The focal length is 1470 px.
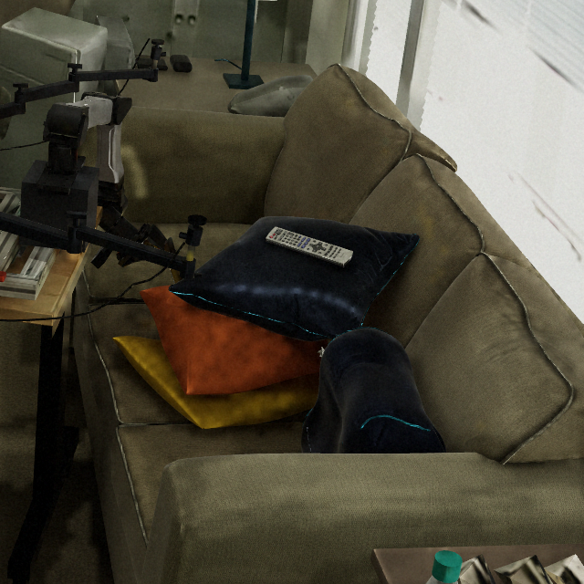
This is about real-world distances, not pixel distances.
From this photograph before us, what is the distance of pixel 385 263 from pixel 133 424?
0.653 metres

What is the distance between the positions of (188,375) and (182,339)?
0.108 metres

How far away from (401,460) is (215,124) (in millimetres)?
1746

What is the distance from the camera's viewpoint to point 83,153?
4.015 m

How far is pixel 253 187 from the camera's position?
4.160 m

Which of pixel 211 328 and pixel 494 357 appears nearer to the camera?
pixel 494 357

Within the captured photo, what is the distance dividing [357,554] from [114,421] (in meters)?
0.879

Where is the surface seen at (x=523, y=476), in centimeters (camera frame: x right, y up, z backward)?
(40.7, -32.5, -258.6)

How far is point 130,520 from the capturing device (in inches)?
113.78

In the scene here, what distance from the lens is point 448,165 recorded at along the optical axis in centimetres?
371.8

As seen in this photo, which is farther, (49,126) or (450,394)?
(49,126)

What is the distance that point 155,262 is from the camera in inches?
103.86

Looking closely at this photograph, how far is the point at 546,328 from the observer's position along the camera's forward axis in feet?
9.491

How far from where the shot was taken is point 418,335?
309.1cm

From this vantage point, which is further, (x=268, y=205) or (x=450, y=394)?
(x=268, y=205)

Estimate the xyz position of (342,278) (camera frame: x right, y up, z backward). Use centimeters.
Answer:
(10.8, 2.8, -314.4)

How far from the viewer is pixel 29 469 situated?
375.8 centimetres
